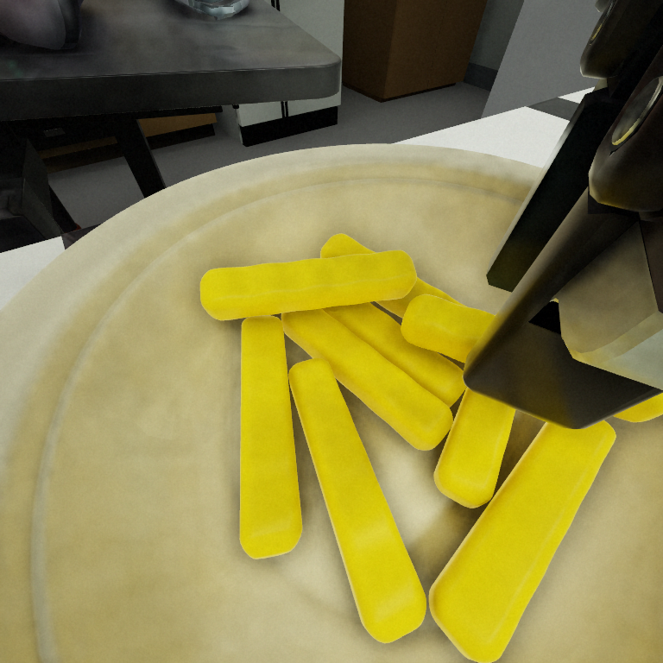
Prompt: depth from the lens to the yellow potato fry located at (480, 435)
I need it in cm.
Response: About 6.6cm.

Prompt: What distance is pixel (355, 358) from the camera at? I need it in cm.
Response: 7.8cm, roughly.

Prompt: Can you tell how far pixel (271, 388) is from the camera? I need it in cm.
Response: I'd say 6.9cm.

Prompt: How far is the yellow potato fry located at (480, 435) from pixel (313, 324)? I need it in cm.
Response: Roughly 4.9cm in a straight line.

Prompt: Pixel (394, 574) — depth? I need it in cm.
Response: Depth: 5.0cm.

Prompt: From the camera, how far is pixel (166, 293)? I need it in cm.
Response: Around 7.3cm.

